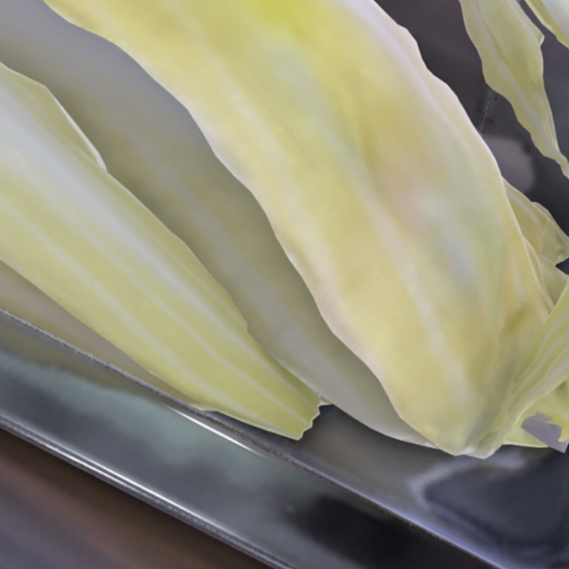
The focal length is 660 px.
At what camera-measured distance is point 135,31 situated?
0.242ft

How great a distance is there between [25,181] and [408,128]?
0.047 m

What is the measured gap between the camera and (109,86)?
9.4cm

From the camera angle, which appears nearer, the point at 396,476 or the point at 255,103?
the point at 255,103

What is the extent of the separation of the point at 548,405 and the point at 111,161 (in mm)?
79

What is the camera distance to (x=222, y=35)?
7.6cm

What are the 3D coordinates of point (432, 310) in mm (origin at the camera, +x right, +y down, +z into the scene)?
(19, 3, 83)

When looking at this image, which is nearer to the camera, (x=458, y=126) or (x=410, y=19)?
(x=458, y=126)

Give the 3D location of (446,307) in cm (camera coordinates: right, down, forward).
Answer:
(2.1, 0.3, 8.5)

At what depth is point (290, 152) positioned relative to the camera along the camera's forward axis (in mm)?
74

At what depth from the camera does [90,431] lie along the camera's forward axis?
0.246 feet

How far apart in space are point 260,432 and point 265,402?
1.4 cm

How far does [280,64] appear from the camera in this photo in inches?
3.04

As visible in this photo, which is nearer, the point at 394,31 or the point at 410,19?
the point at 394,31

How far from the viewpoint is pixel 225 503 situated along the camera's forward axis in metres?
0.075

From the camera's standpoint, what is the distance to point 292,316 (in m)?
0.091

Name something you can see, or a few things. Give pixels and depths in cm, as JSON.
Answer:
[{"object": "cabbage leaves", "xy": [548, 363], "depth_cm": 9.0}, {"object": "cabbage leaf", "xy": [117, 293], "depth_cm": 7.6}]
